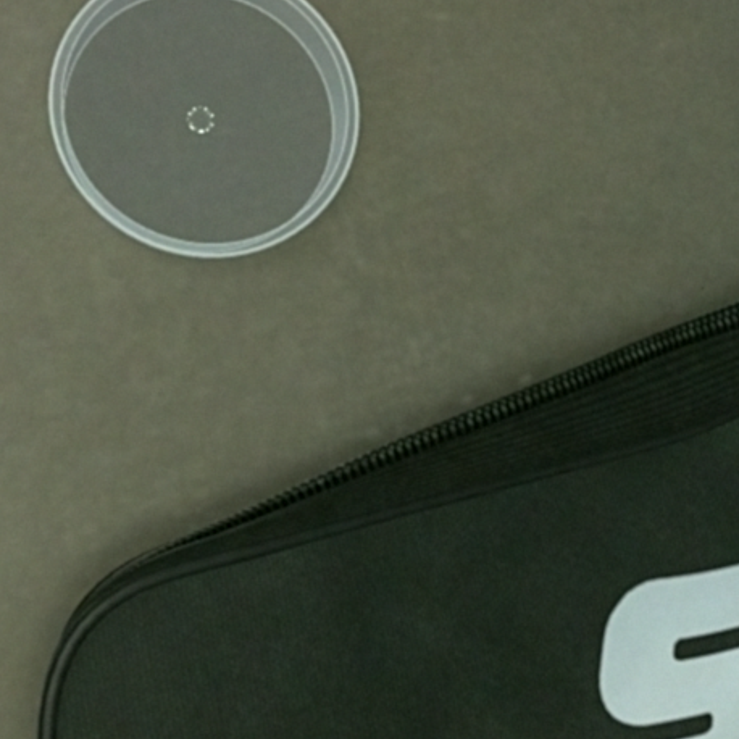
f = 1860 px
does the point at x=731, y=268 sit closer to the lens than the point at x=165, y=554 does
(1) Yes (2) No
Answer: 2
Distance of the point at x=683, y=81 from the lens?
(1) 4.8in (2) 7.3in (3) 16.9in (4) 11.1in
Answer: 3
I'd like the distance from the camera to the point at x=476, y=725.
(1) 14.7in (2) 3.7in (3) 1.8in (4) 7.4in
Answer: 1
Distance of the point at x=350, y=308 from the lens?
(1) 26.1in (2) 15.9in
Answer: 2
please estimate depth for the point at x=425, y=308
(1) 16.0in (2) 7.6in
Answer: 1
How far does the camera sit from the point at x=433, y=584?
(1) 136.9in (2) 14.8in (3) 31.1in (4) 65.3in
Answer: 2
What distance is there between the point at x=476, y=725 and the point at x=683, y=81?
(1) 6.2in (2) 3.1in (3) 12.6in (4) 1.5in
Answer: 1
